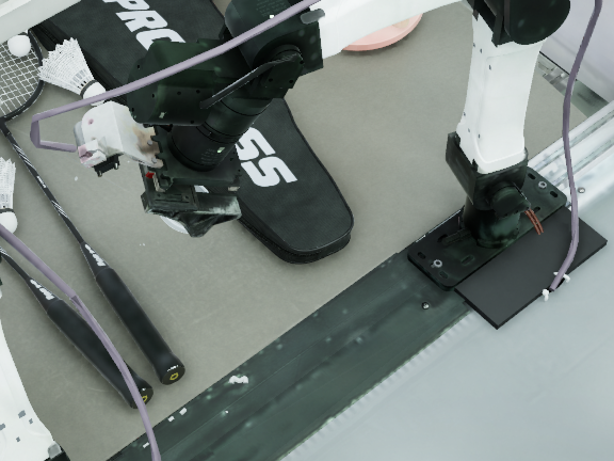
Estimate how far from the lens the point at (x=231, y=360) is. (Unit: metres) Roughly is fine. Roughly 1.5 metres.
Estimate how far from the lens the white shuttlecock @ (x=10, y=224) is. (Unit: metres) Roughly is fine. Roughly 1.6 metres.
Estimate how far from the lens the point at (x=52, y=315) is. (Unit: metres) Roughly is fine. Roughly 1.5 metres.
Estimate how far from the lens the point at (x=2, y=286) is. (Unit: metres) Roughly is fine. Roughly 1.6 metres.
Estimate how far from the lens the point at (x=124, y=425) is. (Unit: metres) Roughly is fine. Roughly 1.5 metres.
